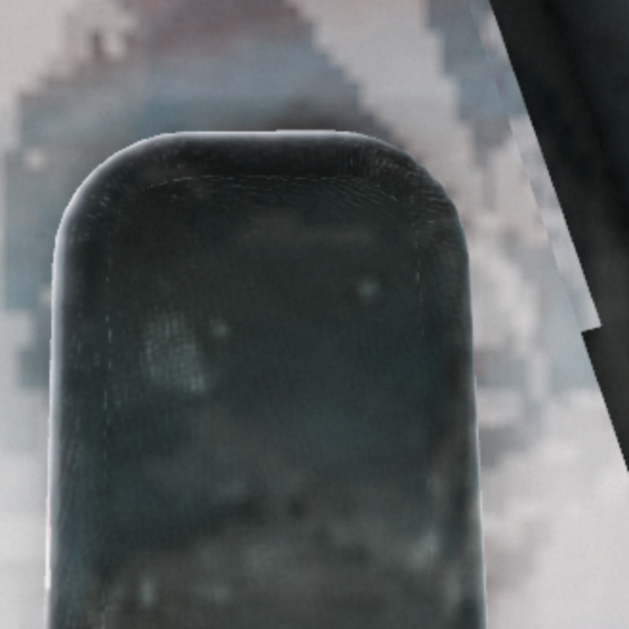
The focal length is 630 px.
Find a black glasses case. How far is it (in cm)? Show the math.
Location: (324, 481)
Edges: (45, 548), (483, 548)
Size in the image = 483 - 45 = 438 px
Physical size ≈ 5.8 cm
Distance from the camera = focal length · physical size / size in the image = 630 · 5.8 / 438 = 8.3 cm
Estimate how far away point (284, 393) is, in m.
0.085
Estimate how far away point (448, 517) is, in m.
0.084
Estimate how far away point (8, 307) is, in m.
0.123
